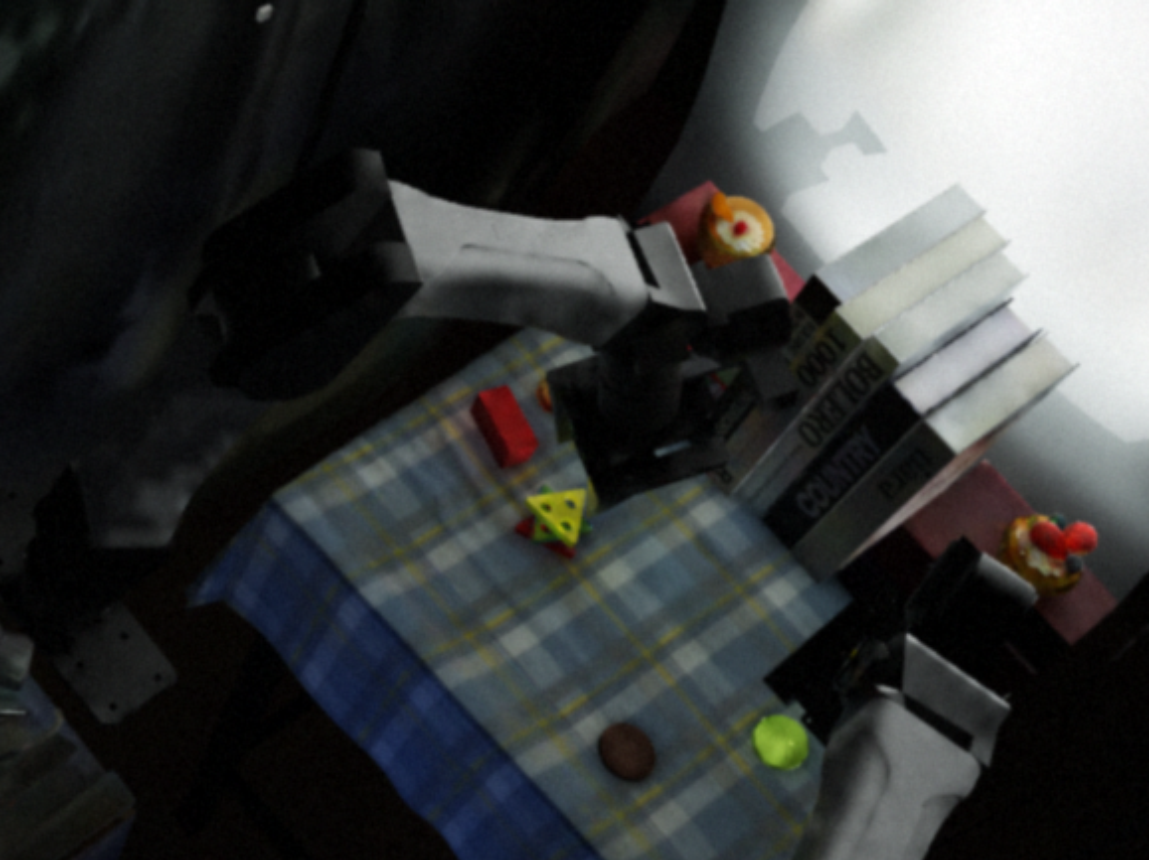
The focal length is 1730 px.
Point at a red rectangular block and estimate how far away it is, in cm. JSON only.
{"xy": [492, 424], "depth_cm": 141.3}
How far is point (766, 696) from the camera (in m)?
1.383
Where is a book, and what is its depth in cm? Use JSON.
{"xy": [851, 320], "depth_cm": 126.4}
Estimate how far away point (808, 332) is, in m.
1.309
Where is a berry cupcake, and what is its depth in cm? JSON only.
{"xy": [1036, 555], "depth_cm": 131.8}
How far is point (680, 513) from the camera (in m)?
1.442
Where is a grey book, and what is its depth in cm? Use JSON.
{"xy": [992, 412], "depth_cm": 128.5}
